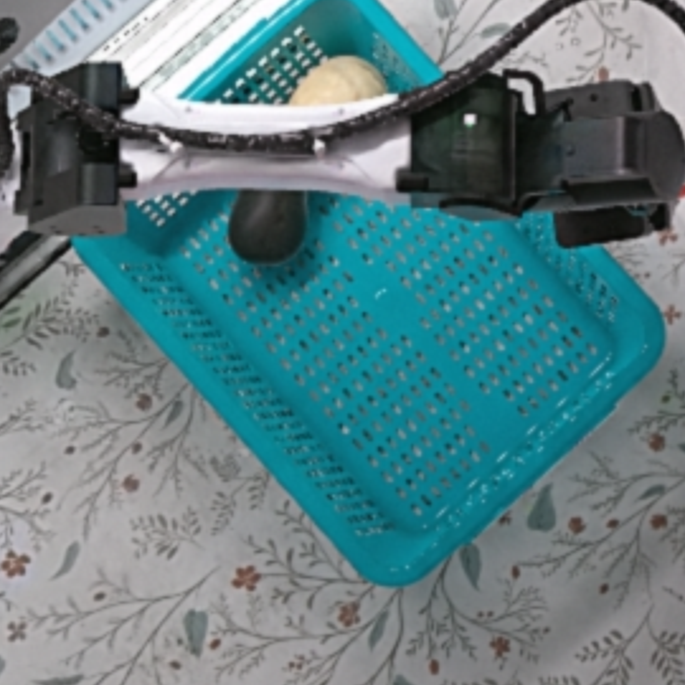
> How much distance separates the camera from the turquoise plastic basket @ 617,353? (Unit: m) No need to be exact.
About 3.7 metres
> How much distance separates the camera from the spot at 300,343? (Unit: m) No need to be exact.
About 3.7 metres
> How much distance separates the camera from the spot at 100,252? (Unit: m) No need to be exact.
About 3.7 metres
